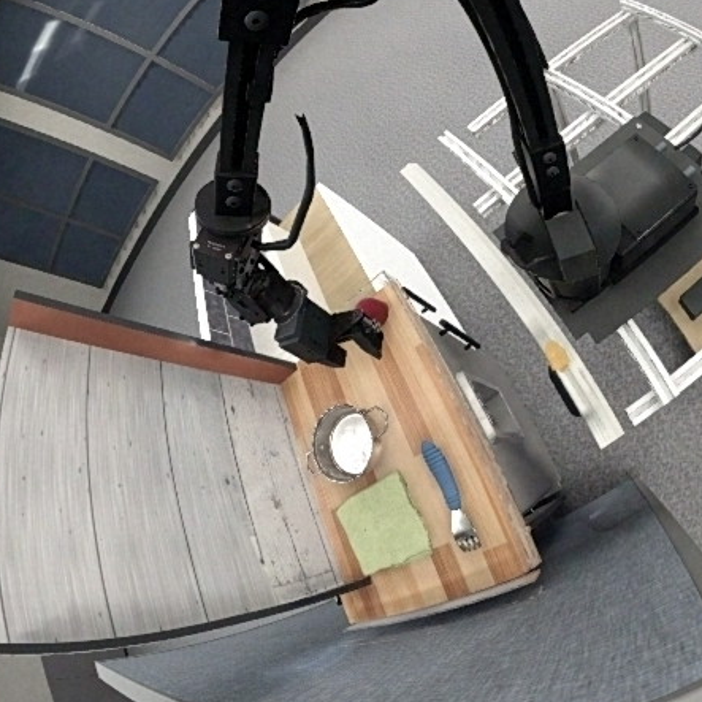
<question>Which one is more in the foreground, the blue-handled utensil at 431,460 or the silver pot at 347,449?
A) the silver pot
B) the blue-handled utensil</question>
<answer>B) the blue-handled utensil</answer>
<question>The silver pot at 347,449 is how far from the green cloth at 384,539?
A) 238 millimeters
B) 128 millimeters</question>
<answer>B) 128 millimeters</answer>
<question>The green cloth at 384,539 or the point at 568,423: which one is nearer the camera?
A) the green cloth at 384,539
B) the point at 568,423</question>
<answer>A) the green cloth at 384,539</answer>
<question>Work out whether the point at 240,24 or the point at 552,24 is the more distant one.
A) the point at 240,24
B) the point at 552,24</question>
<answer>B) the point at 552,24</answer>
